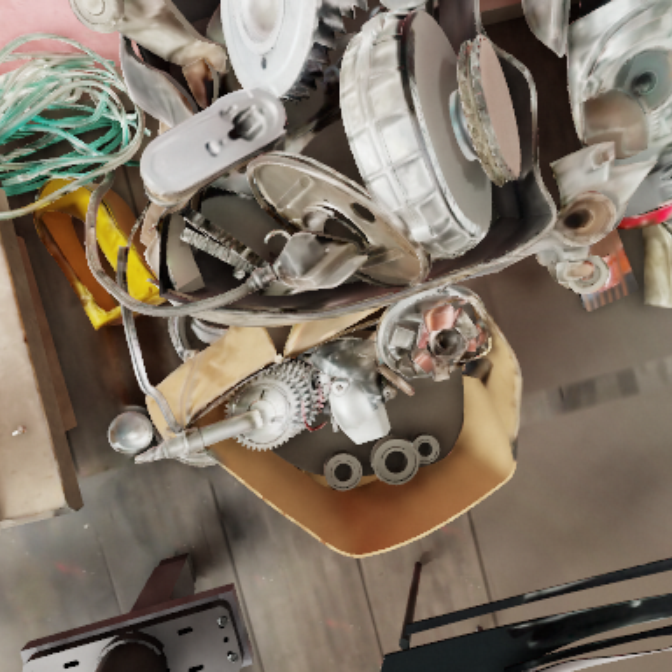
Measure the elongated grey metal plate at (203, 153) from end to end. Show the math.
Real size ≈ 12.3 cm
Endpoints: (143, 185), (279, 100)
Size in the image = √((279 − 143)² + (185 − 100)²) = 160 px
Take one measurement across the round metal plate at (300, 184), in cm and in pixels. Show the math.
Real size ≈ 15.7 cm
Endpoints: (252, 161), (425, 276)
Size in the image = √((425 − 252)² + (276 − 161)²) = 208 px
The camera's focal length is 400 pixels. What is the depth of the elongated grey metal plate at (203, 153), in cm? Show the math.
Distance from the camera = focal length × real size / size in the image = 400 × 12.3 / 160 = 30.8 cm
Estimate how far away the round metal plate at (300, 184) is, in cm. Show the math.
Distance from the camera = focal length × real size / size in the image = 400 × 15.7 / 208 = 30.2 cm
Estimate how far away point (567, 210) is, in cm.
34.6
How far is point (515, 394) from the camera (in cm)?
39.1
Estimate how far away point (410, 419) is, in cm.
48.6
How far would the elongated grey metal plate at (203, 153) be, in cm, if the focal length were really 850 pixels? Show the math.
Distance from the camera = focal length × real size / size in the image = 850 × 12.3 / 160 = 65.3 cm
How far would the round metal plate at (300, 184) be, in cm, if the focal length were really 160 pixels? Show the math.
Distance from the camera = focal length × real size / size in the image = 160 × 15.7 / 208 = 12.1 cm
